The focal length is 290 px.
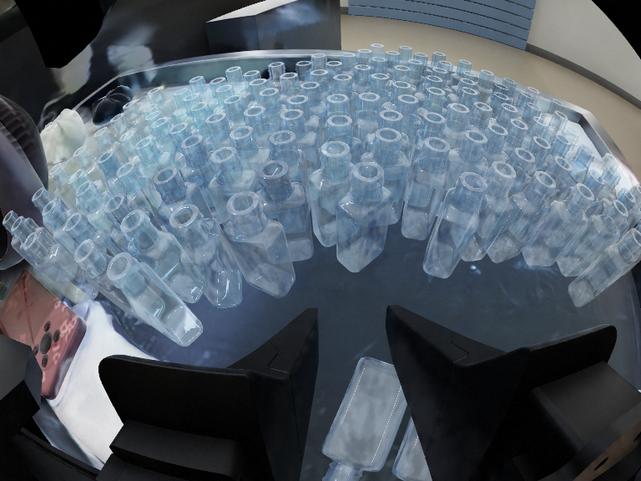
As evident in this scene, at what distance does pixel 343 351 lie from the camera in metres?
0.176

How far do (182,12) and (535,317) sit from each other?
104.6cm

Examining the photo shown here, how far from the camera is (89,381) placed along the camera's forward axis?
149 millimetres

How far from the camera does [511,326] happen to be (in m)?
0.174

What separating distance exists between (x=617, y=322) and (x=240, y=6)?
1.355 m

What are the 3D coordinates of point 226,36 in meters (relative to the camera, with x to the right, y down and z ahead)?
(-0.308, -0.670, 0.753)

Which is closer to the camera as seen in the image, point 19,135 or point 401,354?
point 401,354

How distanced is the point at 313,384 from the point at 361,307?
4.44 inches

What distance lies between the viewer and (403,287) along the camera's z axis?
20.1 cm

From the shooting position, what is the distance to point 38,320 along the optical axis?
168mm

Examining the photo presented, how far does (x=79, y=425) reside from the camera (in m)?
0.122

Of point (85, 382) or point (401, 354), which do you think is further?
point (85, 382)

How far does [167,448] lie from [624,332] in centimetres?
32.8

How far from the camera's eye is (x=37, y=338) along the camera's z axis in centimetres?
15.7

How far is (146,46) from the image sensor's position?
555 mm

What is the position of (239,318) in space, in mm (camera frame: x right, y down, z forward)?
(-56, 55, 192)

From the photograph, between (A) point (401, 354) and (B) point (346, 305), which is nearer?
(A) point (401, 354)
